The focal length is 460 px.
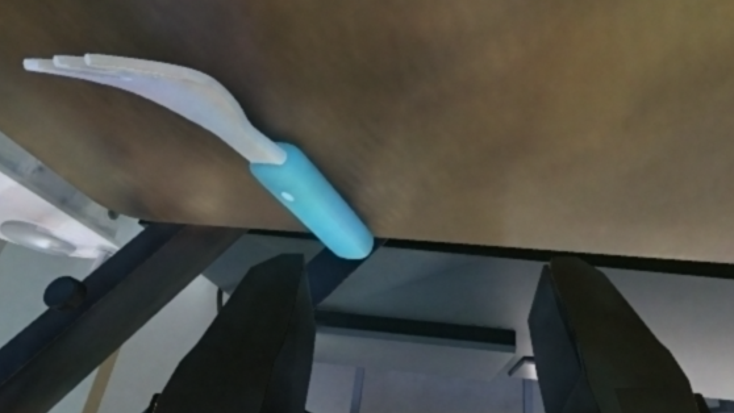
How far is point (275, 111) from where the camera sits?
0.354ft

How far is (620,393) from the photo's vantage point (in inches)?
2.77

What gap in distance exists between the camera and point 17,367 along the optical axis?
0.519 feet

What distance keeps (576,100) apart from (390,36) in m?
0.039

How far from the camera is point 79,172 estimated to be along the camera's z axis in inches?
5.90

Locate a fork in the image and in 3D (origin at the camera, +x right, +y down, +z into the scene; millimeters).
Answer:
(169,92), at (-37, -22, 92)

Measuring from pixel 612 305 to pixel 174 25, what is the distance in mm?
99

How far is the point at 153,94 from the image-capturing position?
3.69 inches

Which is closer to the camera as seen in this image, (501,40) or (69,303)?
(501,40)

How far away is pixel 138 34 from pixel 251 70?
21mm

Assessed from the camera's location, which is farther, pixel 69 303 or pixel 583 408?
pixel 69 303

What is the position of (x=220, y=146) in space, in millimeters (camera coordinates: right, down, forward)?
(-38, -16, 125)

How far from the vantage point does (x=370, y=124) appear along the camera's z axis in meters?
0.107

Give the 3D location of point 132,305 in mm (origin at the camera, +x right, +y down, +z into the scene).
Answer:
(-88, 38, 180)

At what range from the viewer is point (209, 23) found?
0.088m

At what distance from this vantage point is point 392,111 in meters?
0.101

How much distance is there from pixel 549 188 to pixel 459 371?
666 millimetres

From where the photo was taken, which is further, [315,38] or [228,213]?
[228,213]
